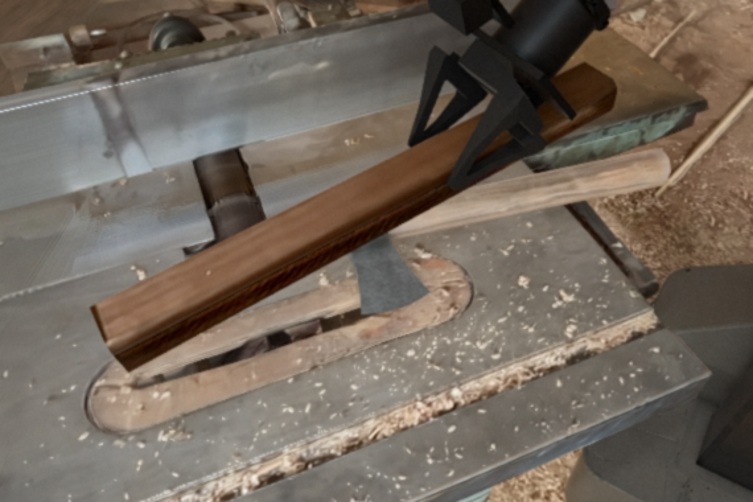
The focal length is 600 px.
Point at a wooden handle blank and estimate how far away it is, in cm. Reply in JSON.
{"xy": [391, 186], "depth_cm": 45.7}
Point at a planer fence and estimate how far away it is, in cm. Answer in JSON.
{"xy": [42, 124], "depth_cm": 61.1}
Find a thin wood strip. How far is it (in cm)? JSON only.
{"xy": [706, 140], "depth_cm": 211.2}
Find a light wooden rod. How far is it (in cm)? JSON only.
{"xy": [494, 197], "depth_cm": 61.6}
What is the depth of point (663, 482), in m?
1.105
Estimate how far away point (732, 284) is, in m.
1.179
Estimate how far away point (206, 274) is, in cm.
42.5
